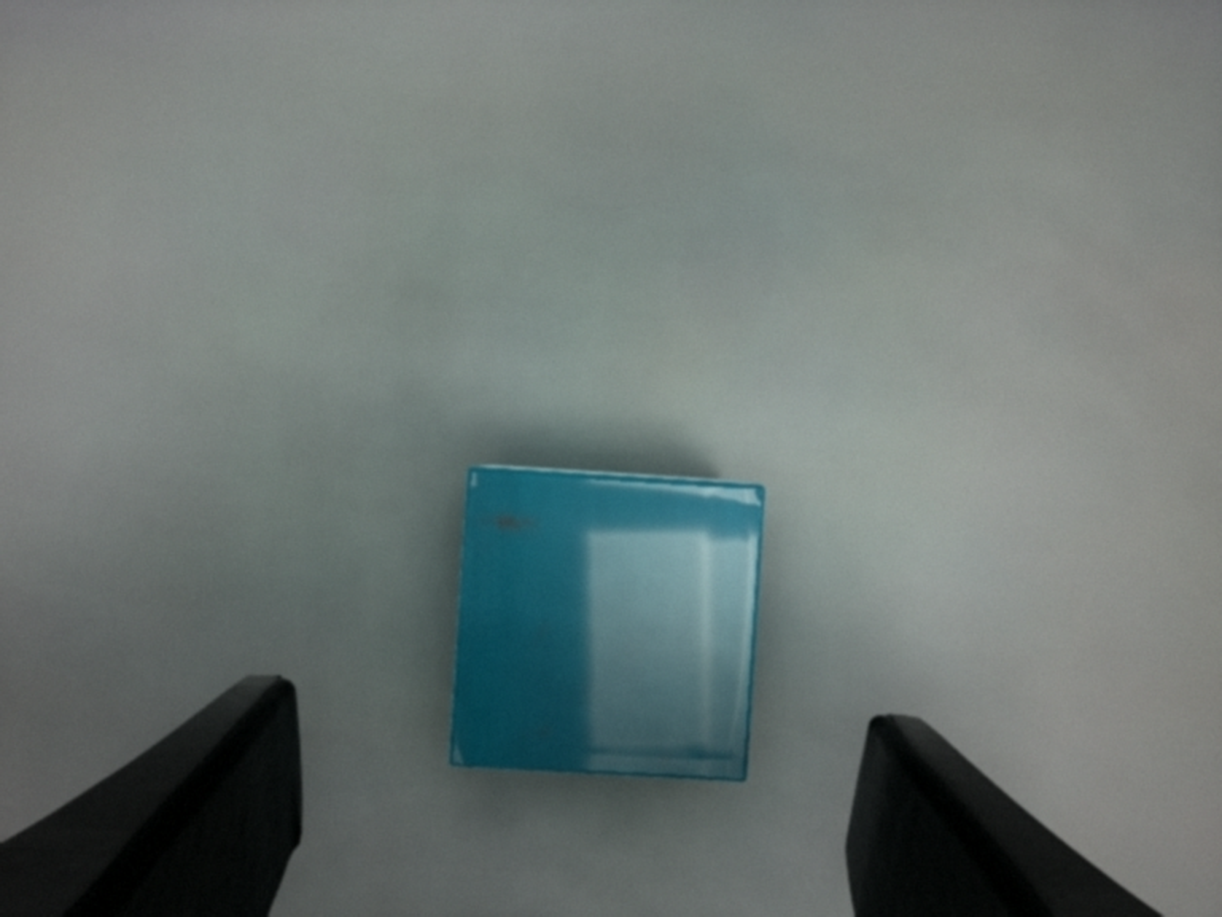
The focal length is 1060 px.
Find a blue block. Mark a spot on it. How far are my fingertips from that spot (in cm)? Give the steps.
Where the fingertips would meet: at (583, 760), depth ≈ 12.4 cm
Blue block: at (662, 596), depth ≈ 13.9 cm
Ahead = object depth − fingertip depth = 13.9 − 12.4 = 1.5 cm
Right of the fingertips ≈ 1.0 cm
Down from the fingertips ≈ -1.7 cm
Distance = √(ahead² + right² + down²) = √(1.5² + 1.0² + (-1.7)²) = 2.5 cm
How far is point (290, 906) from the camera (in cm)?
17.6
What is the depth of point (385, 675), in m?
0.176
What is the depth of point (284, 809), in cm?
11.7
